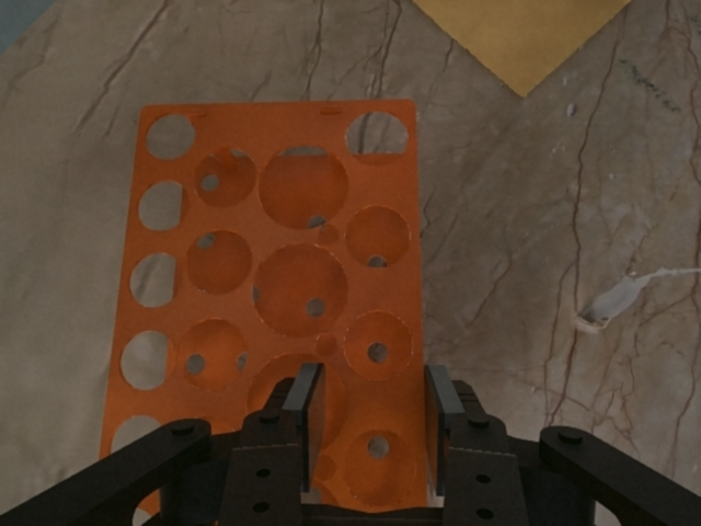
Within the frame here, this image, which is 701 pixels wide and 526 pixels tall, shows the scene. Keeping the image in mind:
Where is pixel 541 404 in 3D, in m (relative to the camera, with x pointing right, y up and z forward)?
(0.095, -0.070, 0.238)

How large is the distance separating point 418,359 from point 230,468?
7.7 cm

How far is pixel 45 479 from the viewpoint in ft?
0.769

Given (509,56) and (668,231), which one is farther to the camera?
(509,56)

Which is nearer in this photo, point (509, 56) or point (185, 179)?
point (185, 179)

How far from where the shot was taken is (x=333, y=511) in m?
0.082

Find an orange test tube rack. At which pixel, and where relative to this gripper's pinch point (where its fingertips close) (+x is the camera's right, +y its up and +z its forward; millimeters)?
(292,192), offset (-32, 73, 57)

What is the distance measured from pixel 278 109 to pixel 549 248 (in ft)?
0.543

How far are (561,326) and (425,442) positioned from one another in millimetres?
138

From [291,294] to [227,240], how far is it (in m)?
0.036

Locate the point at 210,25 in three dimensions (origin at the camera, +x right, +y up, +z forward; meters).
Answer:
(-0.087, 0.147, 0.299)

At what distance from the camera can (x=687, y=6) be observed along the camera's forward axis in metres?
0.294

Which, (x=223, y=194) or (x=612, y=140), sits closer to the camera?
(x=223, y=194)

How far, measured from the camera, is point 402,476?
0.178 m

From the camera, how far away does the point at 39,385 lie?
0.807ft

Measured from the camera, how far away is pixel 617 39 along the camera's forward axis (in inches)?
11.39

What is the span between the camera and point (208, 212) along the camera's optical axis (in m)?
0.162

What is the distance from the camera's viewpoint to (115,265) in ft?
0.856
